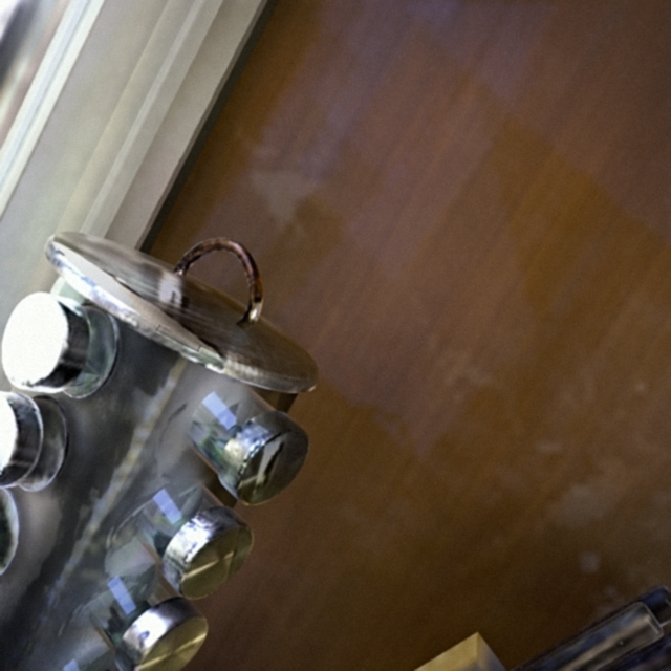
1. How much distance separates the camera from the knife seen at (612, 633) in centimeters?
38.2 cm
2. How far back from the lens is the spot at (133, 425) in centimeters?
34.0 cm
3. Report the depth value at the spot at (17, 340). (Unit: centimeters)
34.0 cm
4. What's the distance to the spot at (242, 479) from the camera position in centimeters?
33.1 cm
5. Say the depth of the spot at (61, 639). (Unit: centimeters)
36.8 cm
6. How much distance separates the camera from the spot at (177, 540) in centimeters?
34.5 cm
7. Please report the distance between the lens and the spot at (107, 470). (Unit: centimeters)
34.5 cm
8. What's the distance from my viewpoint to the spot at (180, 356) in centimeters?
33.2 cm
